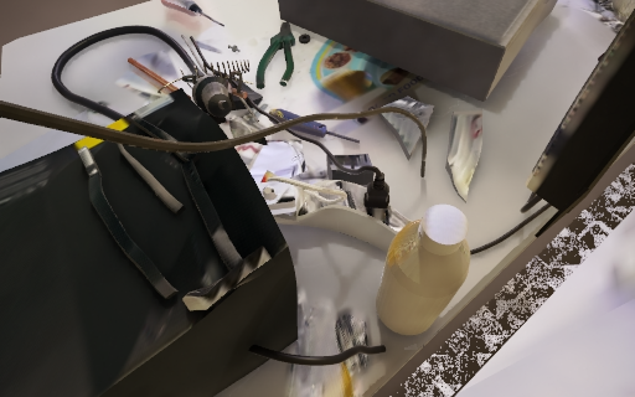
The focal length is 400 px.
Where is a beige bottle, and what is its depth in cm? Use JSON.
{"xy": [429, 274], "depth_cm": 27.4}
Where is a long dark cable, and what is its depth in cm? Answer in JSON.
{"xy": [24, 115], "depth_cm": 12.6}
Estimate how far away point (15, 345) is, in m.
0.273
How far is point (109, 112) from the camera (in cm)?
54.6
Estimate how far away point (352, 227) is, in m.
0.440
